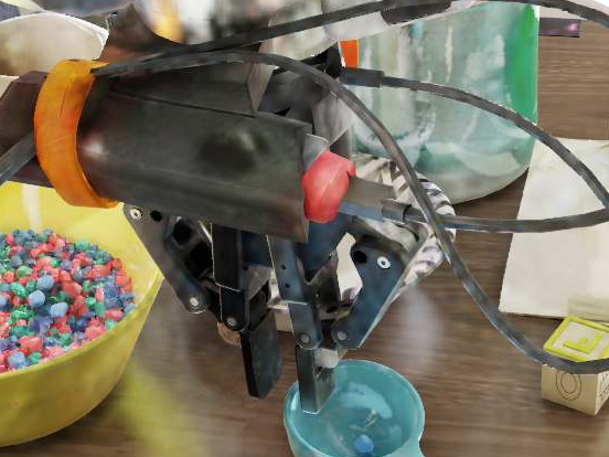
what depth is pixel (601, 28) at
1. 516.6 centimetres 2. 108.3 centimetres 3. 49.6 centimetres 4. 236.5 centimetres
2.
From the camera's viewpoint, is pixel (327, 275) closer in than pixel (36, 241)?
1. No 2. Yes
2.
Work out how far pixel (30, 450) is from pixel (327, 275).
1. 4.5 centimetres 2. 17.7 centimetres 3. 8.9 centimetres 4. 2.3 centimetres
2.
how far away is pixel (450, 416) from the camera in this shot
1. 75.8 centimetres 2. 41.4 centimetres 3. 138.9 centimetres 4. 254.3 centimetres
1.
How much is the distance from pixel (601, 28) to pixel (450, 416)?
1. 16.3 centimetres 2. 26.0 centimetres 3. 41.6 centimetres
3.
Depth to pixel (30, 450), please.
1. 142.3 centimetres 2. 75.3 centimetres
2.
